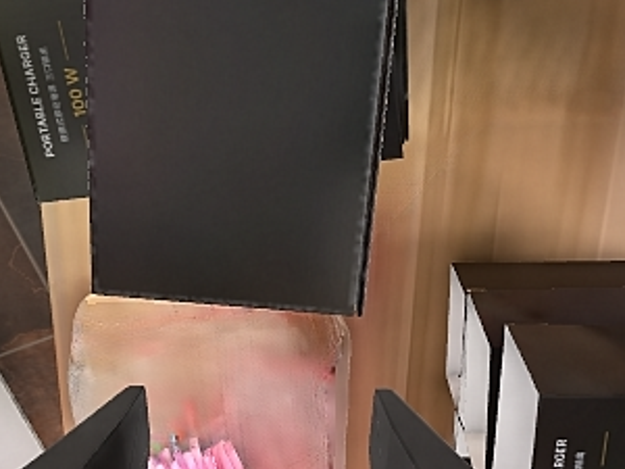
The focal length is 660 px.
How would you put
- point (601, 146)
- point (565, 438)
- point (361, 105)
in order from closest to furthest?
point (361, 105) < point (565, 438) < point (601, 146)

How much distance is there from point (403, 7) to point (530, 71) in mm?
167

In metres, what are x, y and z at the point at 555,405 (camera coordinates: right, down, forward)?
(0.105, 0.074, 0.285)

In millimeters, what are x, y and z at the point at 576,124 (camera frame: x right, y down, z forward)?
(195, -81, 492)

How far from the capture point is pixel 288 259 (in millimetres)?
144

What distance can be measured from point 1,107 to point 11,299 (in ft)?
1.25

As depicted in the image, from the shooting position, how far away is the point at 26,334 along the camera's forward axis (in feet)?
4.46

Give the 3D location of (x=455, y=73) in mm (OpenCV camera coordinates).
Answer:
(104, -116, 485)

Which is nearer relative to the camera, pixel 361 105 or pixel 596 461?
pixel 361 105

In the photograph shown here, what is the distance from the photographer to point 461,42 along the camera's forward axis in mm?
478

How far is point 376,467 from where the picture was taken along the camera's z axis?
110 millimetres

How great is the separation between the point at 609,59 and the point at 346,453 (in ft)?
1.25

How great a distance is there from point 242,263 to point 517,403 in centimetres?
25.7

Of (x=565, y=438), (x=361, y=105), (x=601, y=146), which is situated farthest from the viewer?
(x=601, y=146)

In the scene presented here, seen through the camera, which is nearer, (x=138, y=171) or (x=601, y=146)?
(x=138, y=171)

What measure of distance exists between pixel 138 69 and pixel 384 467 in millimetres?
88

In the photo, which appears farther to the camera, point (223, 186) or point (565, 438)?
point (565, 438)

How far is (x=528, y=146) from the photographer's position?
0.50 metres

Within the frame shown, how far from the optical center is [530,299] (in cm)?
38.8

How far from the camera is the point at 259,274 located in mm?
145

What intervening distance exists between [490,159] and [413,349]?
0.546 ft

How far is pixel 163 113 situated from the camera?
0.445 ft

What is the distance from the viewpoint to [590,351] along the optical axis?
31.4cm
